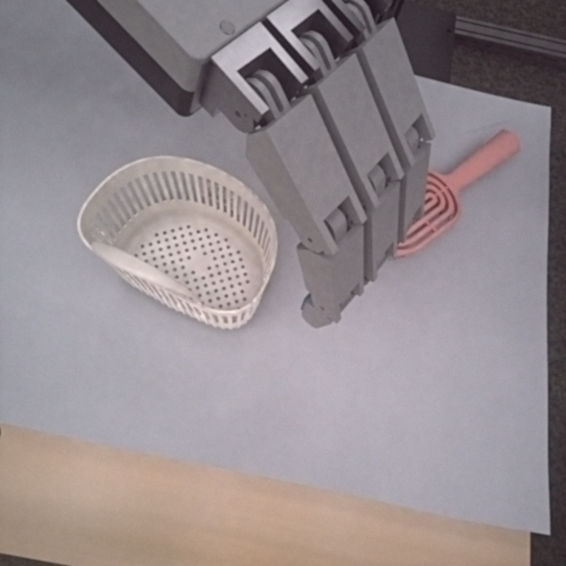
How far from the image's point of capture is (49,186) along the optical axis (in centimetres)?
44.1

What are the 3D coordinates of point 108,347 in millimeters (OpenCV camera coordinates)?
(-169, 63, 401)

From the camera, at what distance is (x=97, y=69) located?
19.16 inches

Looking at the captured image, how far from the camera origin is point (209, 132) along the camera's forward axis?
0.479 meters

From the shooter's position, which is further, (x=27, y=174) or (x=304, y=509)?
(x=27, y=174)

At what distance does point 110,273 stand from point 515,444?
0.444m

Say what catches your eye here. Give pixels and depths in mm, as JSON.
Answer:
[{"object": "white plastic basket", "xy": [194, 214], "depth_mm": 440}, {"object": "pink hairbrush", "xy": [507, 138], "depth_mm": 471}]

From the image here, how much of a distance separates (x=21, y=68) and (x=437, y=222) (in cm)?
50.1

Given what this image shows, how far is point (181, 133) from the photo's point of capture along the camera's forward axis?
47.4cm

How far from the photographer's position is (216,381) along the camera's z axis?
402 millimetres

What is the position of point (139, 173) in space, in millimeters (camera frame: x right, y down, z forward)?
(-124, -95, 358)

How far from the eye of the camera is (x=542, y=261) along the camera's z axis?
0.476m

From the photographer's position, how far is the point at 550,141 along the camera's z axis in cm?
138.3

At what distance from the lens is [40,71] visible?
478 millimetres

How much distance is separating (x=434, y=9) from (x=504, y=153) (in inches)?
28.25

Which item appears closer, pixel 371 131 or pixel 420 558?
pixel 371 131

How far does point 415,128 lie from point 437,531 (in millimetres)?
385
